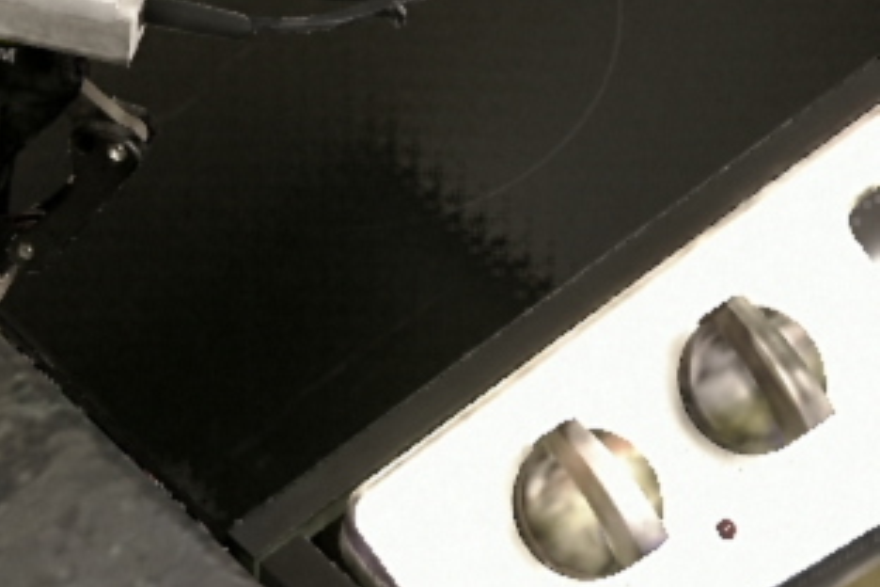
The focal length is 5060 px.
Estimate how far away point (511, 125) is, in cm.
179.9
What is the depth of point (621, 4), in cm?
182.9
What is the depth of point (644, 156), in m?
1.789
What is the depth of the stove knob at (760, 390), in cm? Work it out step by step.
True span ≈ 5.4 cm
Opposite edges: (707, 311), (795, 442)
Span in the image = √((795 − 707)² + (442 − 311)²) = 158 px
Depth = focal length × true span ÷ span in the image = 5060 × 5.4 ÷ 158 = 172.9 cm
